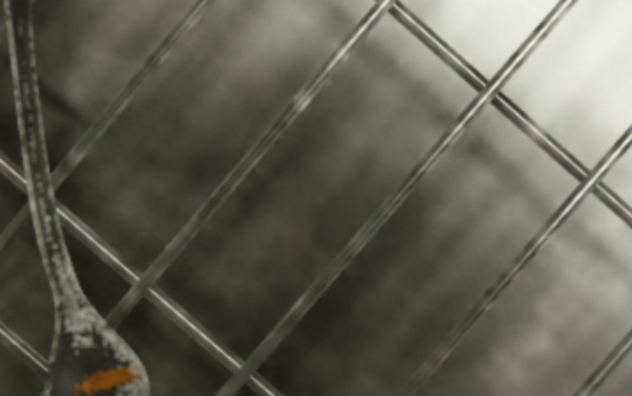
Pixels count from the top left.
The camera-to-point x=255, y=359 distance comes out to 22.1 cm.
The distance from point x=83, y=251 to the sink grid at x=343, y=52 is 7.6 cm.
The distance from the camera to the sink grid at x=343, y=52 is 21.8 cm.
